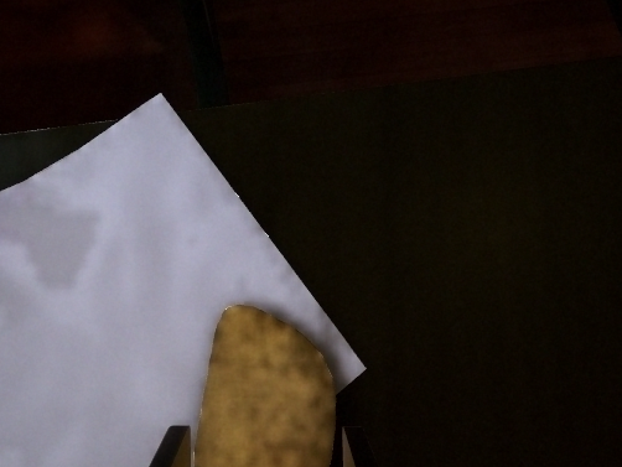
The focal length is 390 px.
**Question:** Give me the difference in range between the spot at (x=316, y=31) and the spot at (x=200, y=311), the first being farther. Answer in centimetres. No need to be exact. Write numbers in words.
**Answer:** eighty-six centimetres

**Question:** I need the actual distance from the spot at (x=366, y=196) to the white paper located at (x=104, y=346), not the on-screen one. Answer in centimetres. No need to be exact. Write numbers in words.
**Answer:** fifteen centimetres

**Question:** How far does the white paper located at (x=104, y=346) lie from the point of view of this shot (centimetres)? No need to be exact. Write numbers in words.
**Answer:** eighteen centimetres

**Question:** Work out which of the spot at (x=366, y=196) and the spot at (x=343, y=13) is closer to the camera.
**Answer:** the spot at (x=366, y=196)

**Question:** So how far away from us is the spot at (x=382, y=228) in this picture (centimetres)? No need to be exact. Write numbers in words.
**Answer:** twenty-one centimetres

